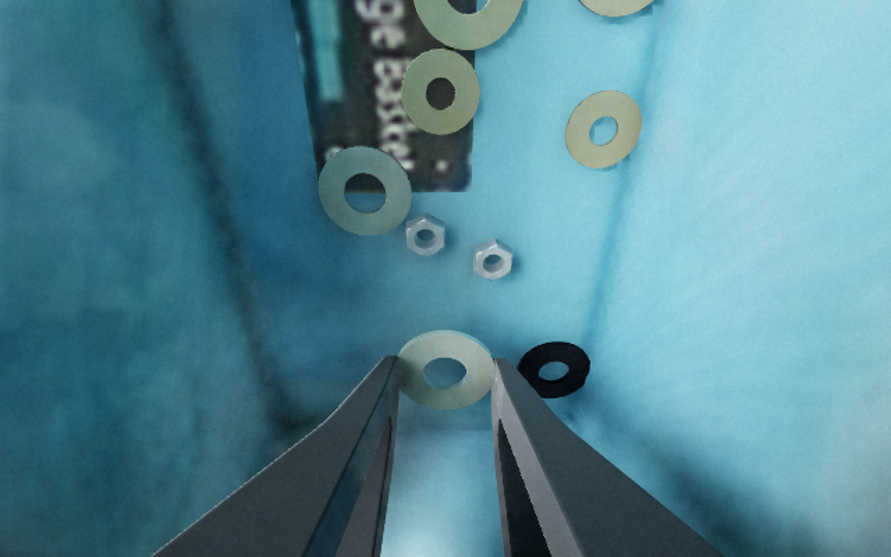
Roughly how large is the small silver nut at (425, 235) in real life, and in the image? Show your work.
Real span ≈ 1.2 cm
Edge pixels: (423, 213), (427, 257)
Apparent span = √((427 − 423)² + (257 − 213)²) = 44 px
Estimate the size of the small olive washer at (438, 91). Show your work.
Real span ≈ 1.8 cm
Edge pixels: (400, 91), (480, 91)
Apparent span = 480 − 400 = 80 px
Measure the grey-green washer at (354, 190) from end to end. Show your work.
Real span ≈ 2.3 cm
Edge pixels: (319, 190), (411, 190)
Apparent span = 411 − 319 = 92 px
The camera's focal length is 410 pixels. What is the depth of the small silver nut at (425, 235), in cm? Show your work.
Depth = focal length × real span ÷ apparent span = 410 × 1.2 ÷ 44 = 11.2 cm
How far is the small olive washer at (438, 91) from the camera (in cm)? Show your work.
Depth = focal length × real span ÷ apparent span = 410 × 1.8 ÷ 80 = 9.2 cm
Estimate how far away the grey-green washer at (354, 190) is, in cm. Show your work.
Depth = focal length × real span ÷ apparent span = 410 × 2.3 ÷ 92 = 10.2 cm
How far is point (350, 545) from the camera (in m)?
0.08
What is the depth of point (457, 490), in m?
0.13
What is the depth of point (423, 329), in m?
0.13
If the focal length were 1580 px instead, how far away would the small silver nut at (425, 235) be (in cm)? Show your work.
Depth = focal length × real span ÷ apparent span = 1580 × 1.2 ÷ 44 = 43.1 cm
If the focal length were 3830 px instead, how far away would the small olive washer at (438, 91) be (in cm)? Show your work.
Depth = focal length × real span ÷ apparent span = 3830 × 1.8 ÷ 80 = 86.2 cm
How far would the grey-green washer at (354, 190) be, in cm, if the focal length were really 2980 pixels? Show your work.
Depth = focal length × real span ÷ apparent span = 2980 × 2.3 ÷ 92 = 74.5 cm
